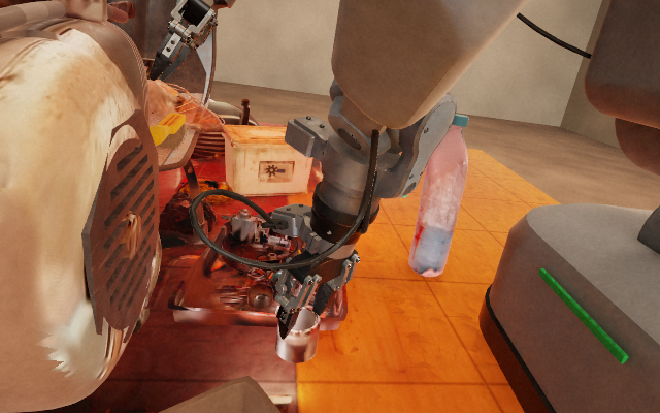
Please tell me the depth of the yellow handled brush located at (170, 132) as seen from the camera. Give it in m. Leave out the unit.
0.612
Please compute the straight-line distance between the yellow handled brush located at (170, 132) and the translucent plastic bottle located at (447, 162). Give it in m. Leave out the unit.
0.502
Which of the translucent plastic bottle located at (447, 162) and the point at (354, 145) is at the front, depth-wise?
point at (354, 145)
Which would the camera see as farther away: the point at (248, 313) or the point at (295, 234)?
point at (248, 313)
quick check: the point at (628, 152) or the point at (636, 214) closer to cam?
point at (628, 152)
